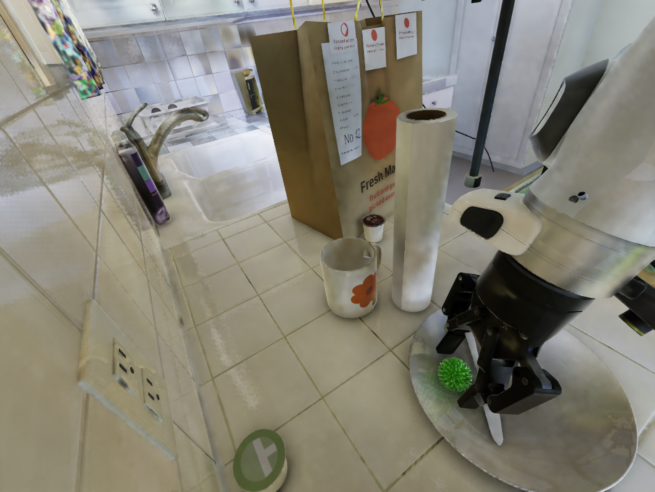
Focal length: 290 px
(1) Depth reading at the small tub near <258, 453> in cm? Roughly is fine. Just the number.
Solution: 28
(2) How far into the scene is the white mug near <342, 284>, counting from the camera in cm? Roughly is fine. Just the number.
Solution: 41
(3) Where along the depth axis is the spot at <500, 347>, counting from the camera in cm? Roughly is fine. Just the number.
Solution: 26
